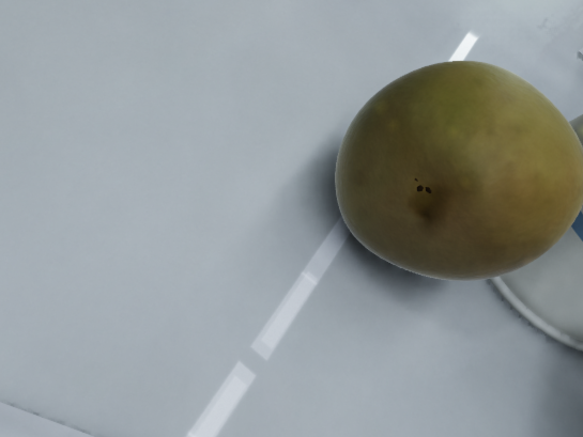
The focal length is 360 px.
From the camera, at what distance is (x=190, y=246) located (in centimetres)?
11.4

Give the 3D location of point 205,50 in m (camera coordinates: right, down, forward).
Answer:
(-0.039, -0.076, 0.155)

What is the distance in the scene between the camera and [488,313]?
0.466ft

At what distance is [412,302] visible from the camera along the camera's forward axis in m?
0.133

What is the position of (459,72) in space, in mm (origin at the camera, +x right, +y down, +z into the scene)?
(42, -37, 96)

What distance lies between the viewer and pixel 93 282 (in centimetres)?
9.9

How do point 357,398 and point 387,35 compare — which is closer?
point 357,398

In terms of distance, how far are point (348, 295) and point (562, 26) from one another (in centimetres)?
28.4

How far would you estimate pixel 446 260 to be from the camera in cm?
10.0

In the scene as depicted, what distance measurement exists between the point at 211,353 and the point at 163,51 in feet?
0.407

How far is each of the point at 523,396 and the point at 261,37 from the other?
0.178 m

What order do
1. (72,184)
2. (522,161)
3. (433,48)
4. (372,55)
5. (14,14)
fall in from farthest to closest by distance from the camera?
(433,48), (372,55), (14,14), (72,184), (522,161)

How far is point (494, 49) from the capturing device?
23.5cm

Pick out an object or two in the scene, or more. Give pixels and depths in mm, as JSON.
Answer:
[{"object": "pear", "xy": [430, 182], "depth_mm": 92}]

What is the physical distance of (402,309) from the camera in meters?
0.131

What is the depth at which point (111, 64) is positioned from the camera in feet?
0.442
